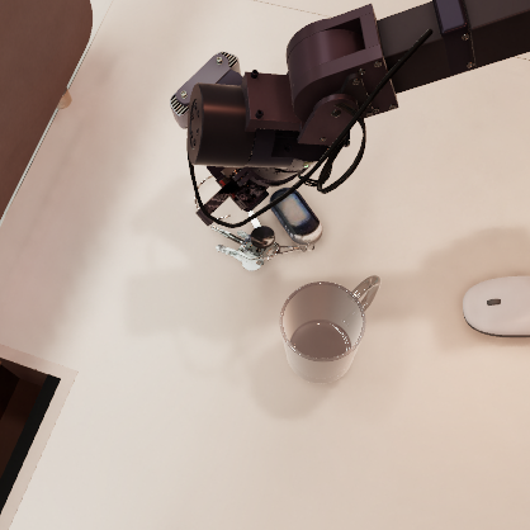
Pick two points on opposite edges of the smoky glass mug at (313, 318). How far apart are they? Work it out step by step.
Actual span ≈ 7.5 cm
Endpoints: (282, 307), (363, 335)
Span in pixels = √((363 − 282)² + (335 − 307)²) = 86 px
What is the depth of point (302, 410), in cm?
72.0
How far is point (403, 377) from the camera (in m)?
0.721
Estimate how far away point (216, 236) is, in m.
0.794
